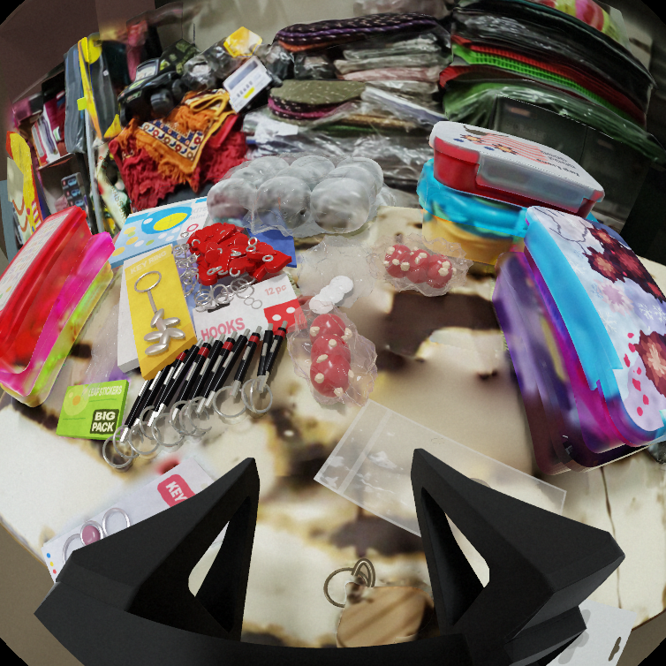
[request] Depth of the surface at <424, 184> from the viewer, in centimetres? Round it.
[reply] ~27 centimetres
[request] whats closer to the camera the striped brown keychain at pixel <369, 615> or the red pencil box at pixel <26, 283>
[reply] the striped brown keychain
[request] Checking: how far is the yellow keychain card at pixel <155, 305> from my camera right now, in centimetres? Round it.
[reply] ~25 centimetres
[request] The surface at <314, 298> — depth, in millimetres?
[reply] ~266 millimetres
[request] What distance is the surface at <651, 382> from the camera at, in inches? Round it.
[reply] ~4 inches
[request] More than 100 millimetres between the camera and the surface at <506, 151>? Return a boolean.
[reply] true
